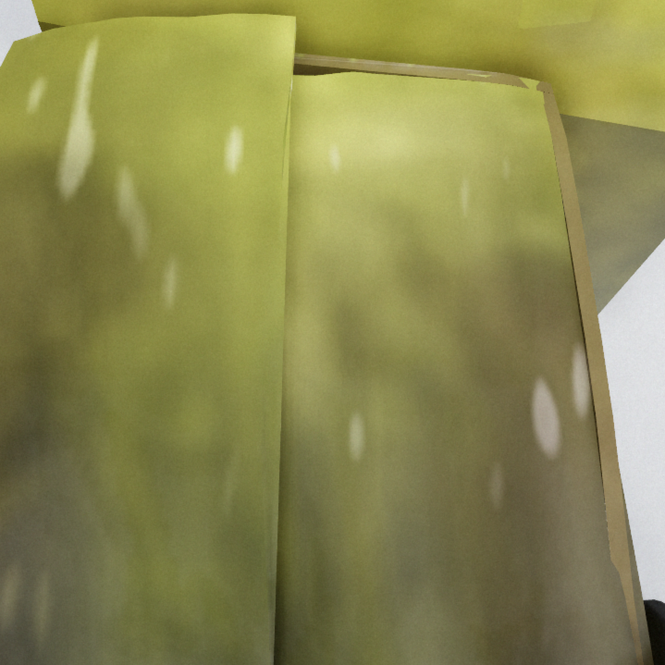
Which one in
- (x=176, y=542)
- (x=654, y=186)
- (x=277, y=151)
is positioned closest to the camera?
(x=176, y=542)

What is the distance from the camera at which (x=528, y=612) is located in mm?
97

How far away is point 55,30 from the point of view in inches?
5.12

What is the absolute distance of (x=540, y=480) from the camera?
0.10 metres

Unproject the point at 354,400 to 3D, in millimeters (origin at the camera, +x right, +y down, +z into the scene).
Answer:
(3, 9, 106)

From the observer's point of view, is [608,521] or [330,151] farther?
[330,151]

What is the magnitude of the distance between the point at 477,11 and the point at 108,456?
96 mm

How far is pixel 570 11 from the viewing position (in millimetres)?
139

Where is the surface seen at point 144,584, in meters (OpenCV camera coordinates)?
(-0.021, 0.029, 0.089)

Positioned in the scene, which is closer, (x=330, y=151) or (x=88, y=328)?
(x=88, y=328)

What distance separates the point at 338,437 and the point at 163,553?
0.03 m

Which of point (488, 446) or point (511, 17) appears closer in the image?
point (488, 446)

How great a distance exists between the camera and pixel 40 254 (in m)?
0.11

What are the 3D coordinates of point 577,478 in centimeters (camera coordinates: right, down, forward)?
(3.1, 1.9, 10.5)

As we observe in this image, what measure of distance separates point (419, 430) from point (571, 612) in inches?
1.11

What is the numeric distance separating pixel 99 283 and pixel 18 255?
1.3cm

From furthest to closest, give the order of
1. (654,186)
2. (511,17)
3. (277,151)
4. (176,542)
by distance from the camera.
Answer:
(654,186)
(511,17)
(277,151)
(176,542)

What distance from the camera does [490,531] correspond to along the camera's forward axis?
3.98 inches

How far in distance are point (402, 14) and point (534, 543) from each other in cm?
9.2

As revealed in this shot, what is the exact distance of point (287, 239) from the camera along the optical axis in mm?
116

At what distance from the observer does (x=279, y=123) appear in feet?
0.39

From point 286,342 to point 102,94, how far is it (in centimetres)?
4.9

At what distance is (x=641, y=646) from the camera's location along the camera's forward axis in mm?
97
